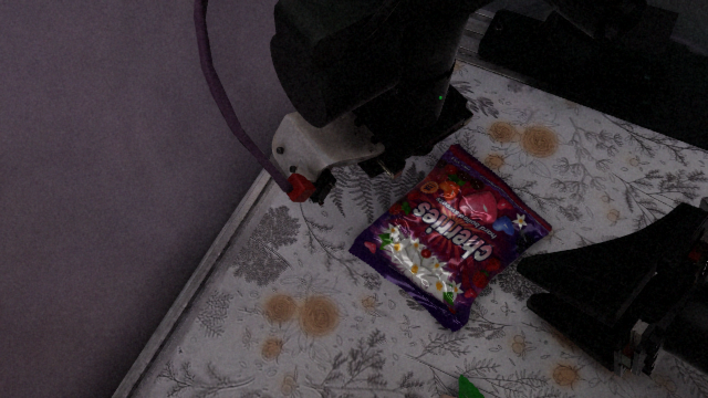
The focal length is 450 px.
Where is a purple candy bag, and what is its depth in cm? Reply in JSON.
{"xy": [454, 243], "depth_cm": 43.5}
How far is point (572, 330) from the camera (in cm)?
37.4
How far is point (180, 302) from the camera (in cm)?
48.9
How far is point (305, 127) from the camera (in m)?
0.331
